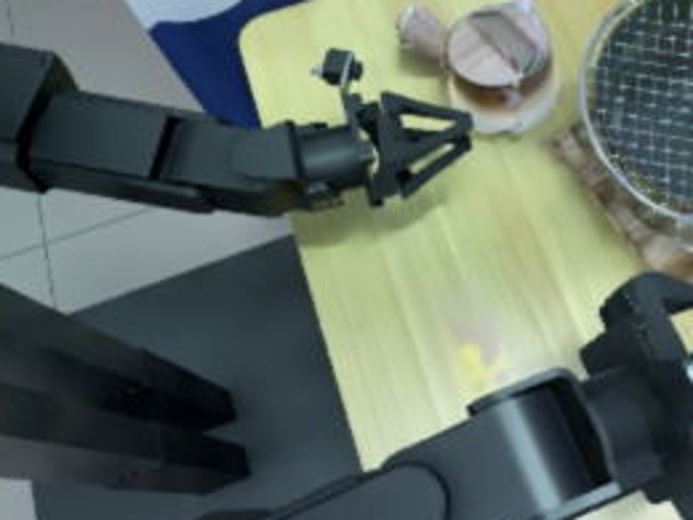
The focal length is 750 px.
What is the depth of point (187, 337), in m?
1.28
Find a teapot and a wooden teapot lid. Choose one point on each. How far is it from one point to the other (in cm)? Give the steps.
Teapot: pixel (526, 116), depth ≈ 79.1 cm
Wooden teapot lid: pixel (497, 52), depth ≈ 74.1 cm
Difference across the image ≈ 6.7 cm
Depth difference = 79.1 - 74.1 = 5.0 cm
Straight-line distance = sqrt(difference across the image^2 + depth difference^2) = sqrt(6.7^2 + 5.0^2) = 8.4 cm
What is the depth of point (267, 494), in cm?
117.9
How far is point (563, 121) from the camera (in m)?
0.85
